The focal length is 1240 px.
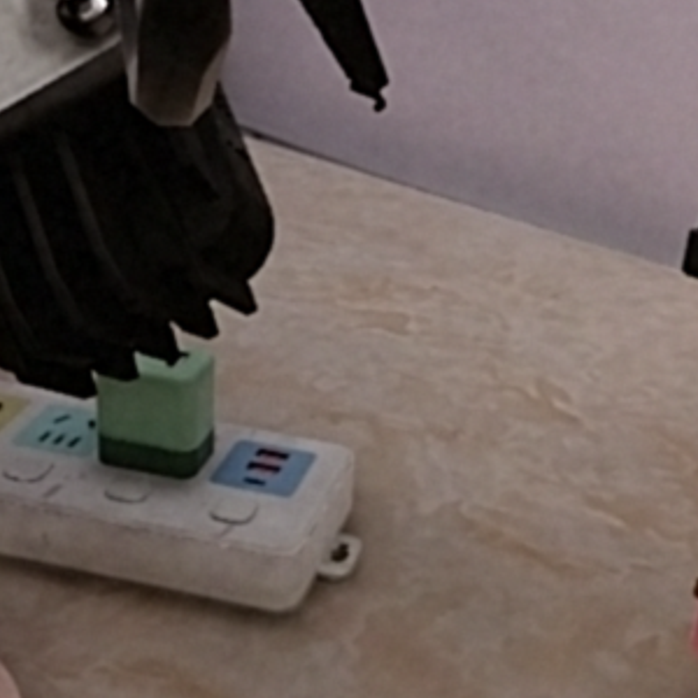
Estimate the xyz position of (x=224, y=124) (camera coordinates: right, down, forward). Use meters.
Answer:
(-0.014, -0.025, 0.138)

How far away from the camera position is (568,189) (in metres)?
0.874

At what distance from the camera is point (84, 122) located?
5.10 inches

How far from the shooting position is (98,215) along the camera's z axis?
127 mm

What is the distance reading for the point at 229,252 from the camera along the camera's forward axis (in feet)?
0.442

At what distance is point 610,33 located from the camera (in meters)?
0.811

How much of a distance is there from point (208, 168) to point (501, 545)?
0.406m

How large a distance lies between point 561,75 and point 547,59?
0.015 metres

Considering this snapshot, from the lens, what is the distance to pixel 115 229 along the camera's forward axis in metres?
0.130

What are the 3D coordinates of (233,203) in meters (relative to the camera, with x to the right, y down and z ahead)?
(-0.012, -0.015, 0.133)

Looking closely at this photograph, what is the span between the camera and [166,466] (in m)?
0.496

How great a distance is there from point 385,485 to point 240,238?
1.404 ft

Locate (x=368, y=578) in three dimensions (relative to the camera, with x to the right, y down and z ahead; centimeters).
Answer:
(0.8, 8.9, 49.8)

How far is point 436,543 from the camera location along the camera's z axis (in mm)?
519

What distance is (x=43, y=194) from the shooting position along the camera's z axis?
13.2cm

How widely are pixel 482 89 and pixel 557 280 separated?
0.196m

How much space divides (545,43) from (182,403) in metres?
0.475

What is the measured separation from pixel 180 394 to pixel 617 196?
46.4 cm
